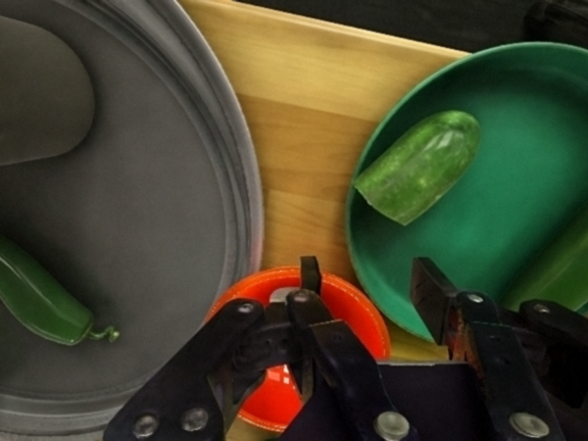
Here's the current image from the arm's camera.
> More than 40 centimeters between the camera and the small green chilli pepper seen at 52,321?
No
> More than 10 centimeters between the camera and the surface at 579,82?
Yes
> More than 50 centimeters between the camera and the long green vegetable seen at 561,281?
No
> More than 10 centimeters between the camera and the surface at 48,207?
Yes
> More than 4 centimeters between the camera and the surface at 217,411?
Yes
